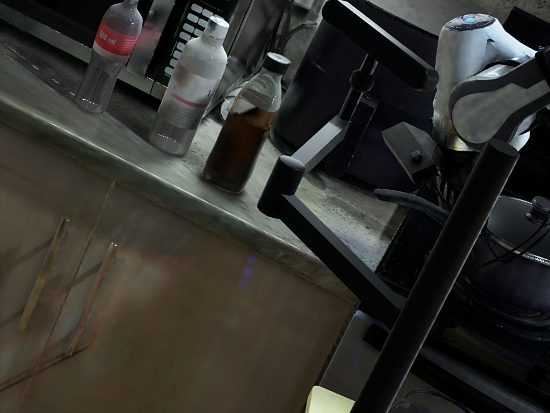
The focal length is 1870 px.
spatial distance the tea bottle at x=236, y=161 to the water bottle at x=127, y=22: 0.26 metres
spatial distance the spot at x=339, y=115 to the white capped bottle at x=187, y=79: 0.55 metres
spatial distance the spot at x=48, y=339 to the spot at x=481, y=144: 0.84 metres
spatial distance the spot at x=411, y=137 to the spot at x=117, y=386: 0.65 metres
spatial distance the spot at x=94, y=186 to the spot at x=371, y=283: 0.93 metres
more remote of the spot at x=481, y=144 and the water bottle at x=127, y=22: The water bottle at x=127, y=22
